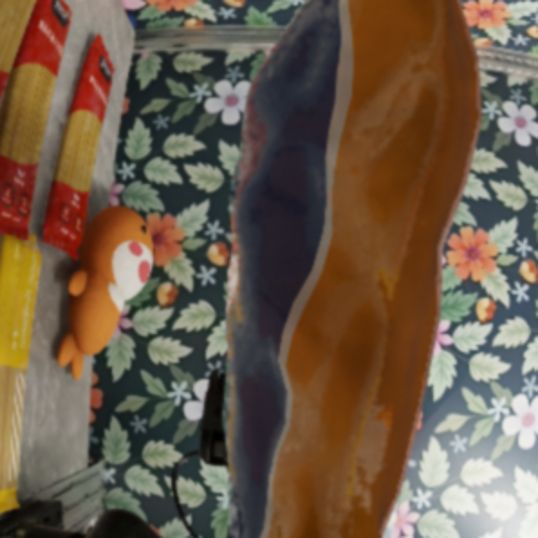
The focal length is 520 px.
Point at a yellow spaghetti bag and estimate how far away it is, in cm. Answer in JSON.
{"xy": [6, 470], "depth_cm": 47.5}
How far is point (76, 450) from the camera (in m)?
0.697
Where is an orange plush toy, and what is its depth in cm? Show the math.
Position in the image: (114, 269)
Opposite edges: (74, 378), (132, 209)
Size in the image = √((132 − 74)² + (378 − 209)²) = 179 px
Real size ≈ 23.3 cm
Distance = focal length × real size / size in the image = 520 × 23.3 / 179 = 67.7 cm
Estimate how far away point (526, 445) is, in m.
0.747
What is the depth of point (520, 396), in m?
0.753
